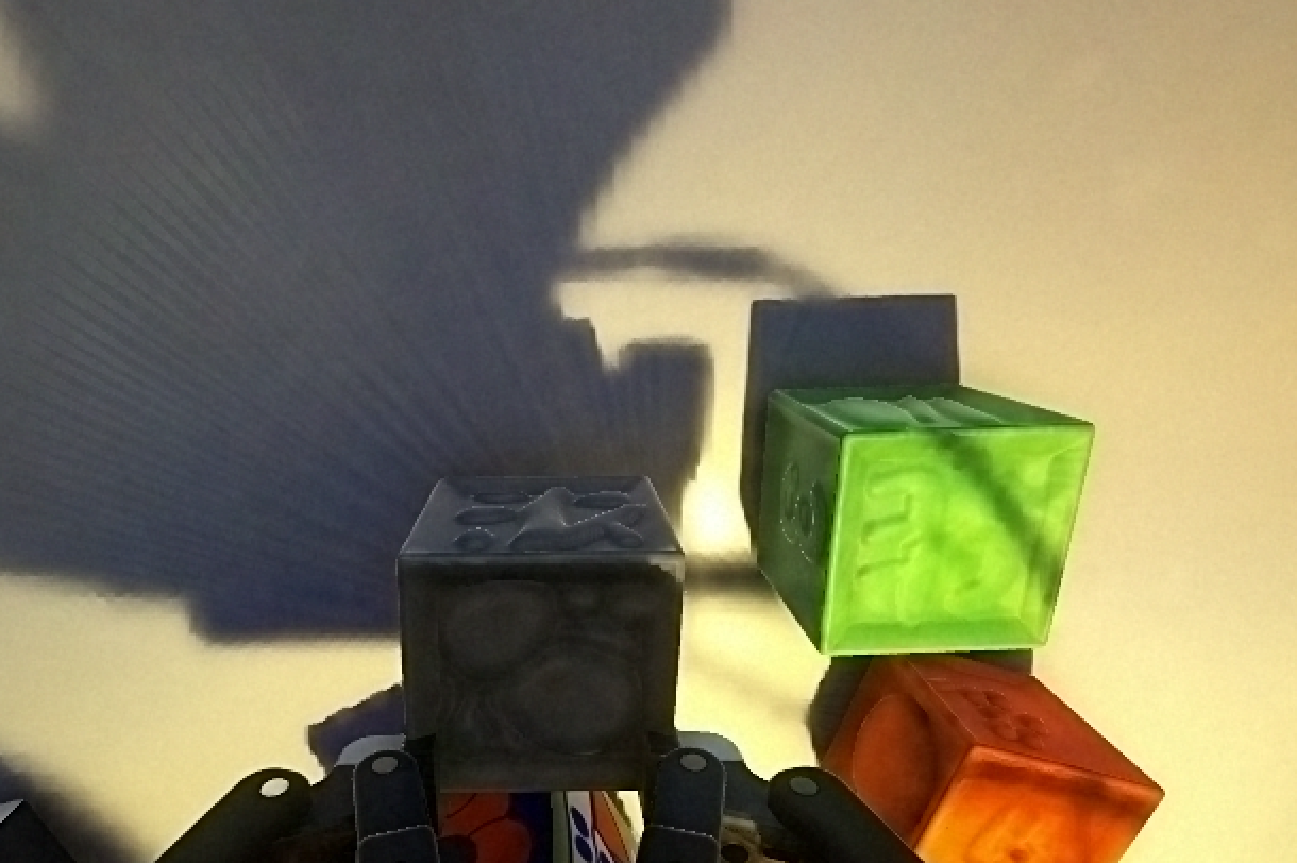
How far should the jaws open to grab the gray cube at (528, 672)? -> 2.1 in
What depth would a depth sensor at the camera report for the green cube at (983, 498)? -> 6.2 in
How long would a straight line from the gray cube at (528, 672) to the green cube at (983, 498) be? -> 4.2 in
